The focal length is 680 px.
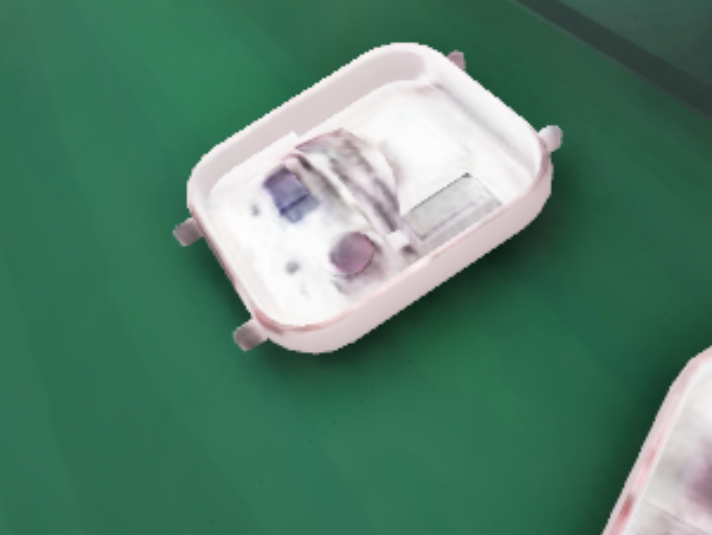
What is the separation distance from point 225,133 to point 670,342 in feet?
0.26

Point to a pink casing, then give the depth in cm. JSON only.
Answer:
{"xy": [429, 155], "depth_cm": 10.2}

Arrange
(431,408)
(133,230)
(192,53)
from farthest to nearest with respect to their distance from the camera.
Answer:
(192,53) > (133,230) > (431,408)

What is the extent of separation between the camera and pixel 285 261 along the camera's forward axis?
96 mm

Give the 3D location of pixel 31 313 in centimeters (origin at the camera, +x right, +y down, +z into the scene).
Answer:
(-5.3, 0.7, 10.8)

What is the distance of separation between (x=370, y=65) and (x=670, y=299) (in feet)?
0.18

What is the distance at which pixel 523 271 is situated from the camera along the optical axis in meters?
0.09

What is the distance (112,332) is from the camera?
0.10m

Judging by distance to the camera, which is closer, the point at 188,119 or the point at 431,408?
the point at 431,408

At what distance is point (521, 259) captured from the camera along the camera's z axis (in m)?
0.09

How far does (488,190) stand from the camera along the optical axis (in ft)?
0.31

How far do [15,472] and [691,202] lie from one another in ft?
0.33

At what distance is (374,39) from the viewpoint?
12.5 centimetres

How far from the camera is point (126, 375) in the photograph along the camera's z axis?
0.10m

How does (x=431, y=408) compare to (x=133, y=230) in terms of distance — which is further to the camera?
(x=133, y=230)

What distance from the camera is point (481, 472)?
8.1cm

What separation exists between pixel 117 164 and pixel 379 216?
0.187 feet

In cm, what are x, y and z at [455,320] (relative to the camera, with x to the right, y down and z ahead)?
(1.3, 0.7, 9.1)
